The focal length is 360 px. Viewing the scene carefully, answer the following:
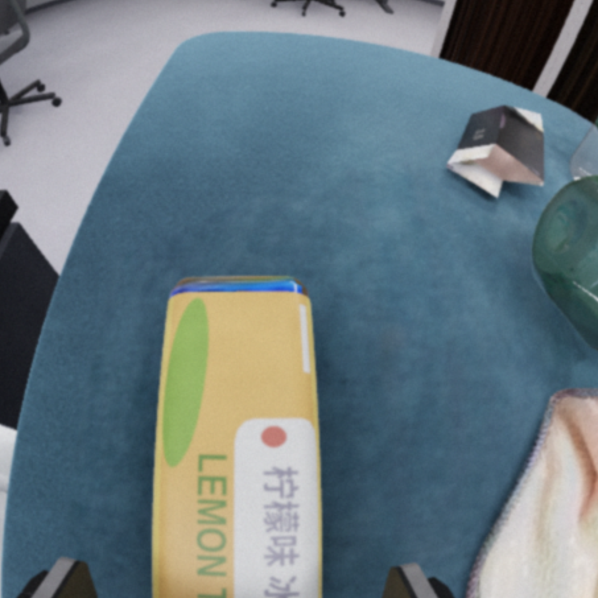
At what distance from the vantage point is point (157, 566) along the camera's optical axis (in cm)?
8.2

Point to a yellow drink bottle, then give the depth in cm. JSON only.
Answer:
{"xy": [203, 527], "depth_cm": 8.9}

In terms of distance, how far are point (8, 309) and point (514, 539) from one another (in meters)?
0.354

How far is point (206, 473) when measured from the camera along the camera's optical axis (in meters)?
0.097

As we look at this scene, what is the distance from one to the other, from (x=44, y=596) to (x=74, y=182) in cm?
150.4

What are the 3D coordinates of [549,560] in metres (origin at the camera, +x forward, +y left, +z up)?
(0.130, -0.146, -0.136)

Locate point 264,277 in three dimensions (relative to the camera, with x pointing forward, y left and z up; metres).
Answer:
(0.135, 0.013, 0.008)

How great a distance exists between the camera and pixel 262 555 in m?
0.087

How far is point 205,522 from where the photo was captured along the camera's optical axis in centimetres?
8.9

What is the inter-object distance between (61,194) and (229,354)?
1.433 m

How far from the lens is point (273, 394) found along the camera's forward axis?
11.2 centimetres

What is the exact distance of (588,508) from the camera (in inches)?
5.54

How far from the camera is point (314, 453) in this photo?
107mm

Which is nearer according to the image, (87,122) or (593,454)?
(593,454)

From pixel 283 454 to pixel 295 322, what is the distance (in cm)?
4.5

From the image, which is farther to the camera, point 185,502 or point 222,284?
point 222,284

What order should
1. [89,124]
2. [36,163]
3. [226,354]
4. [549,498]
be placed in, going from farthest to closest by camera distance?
[89,124]
[36,163]
[549,498]
[226,354]

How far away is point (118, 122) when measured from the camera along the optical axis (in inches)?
55.34
